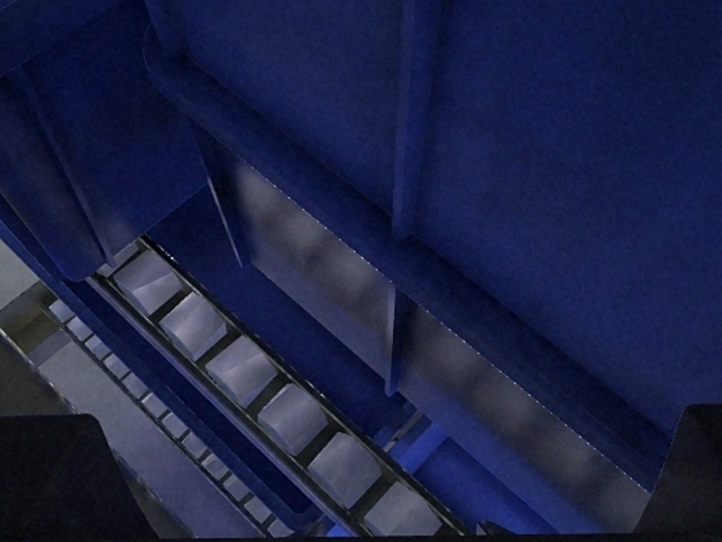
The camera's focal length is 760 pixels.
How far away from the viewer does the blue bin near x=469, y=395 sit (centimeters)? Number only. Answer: 30.8
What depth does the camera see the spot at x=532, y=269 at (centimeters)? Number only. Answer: 20.2
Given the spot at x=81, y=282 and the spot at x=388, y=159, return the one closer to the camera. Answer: spot at x=388, y=159
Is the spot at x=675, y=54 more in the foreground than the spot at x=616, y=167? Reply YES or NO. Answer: YES
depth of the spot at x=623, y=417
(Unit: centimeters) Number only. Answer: 21.5
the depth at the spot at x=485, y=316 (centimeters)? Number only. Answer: 22.8
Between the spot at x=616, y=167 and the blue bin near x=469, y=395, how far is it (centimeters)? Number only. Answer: 17.2
